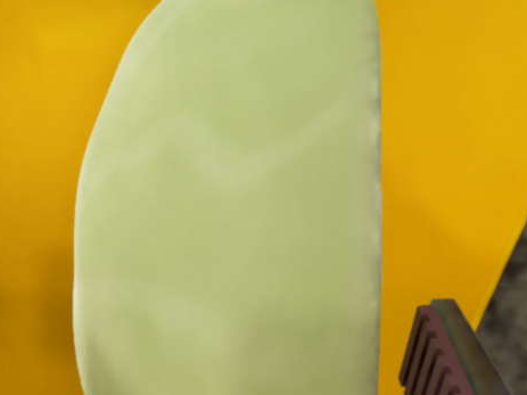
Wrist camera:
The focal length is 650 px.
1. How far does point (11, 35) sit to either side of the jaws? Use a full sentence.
The arm's lateral step to align the jaws with point (11, 35) is 51 millimeters to the left.
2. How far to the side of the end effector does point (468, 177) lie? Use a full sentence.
The left/right gap between the gripper fingers and point (468, 177) measures 80 millimeters to the right.
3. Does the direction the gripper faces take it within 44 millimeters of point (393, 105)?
No.
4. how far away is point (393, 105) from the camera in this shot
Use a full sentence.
The depth of point (393, 105) is 184 millimeters.
